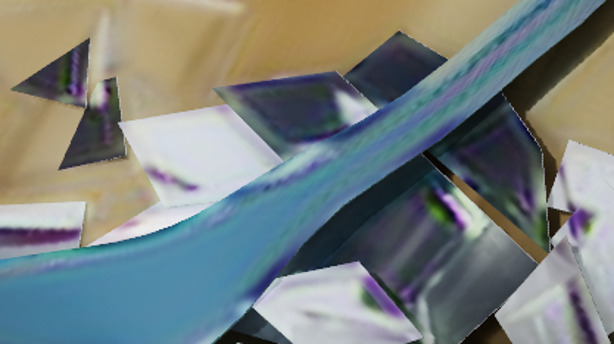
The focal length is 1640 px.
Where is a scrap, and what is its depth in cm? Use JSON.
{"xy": [566, 302], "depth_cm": 30.4}
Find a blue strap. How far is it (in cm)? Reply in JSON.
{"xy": [94, 284], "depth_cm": 30.9}
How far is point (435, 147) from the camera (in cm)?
32.8
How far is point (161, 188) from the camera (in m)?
0.333
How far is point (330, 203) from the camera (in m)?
0.315
